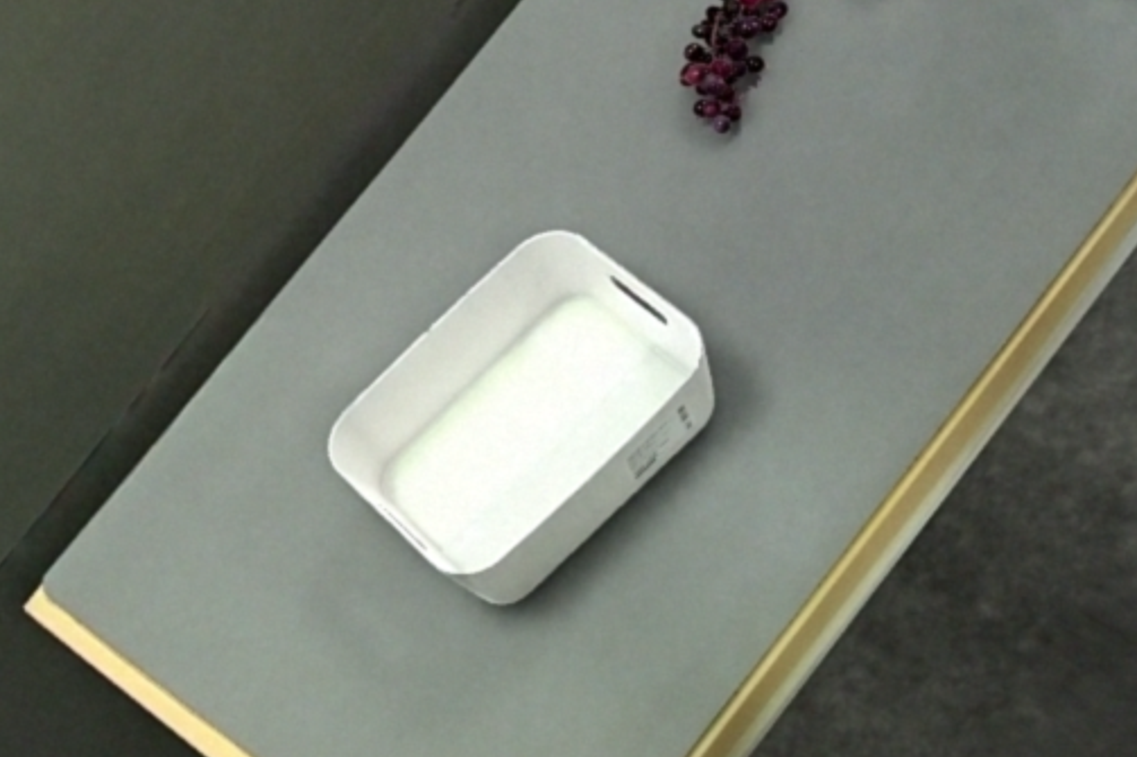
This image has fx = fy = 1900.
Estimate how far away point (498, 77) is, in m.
1.861
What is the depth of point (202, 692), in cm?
167.4
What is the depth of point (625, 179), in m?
1.741
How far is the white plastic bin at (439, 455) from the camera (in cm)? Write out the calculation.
Physical size ~ 29.4 cm
Opposite edges: (404, 537), (653, 289)
Size in pixels = sqrt((653 - 404)**2 + (537 - 289)**2) = 351 px
Depth = focal length * physical size / size in pixels = 1900 * 29.4 / 351 = 159.1 cm
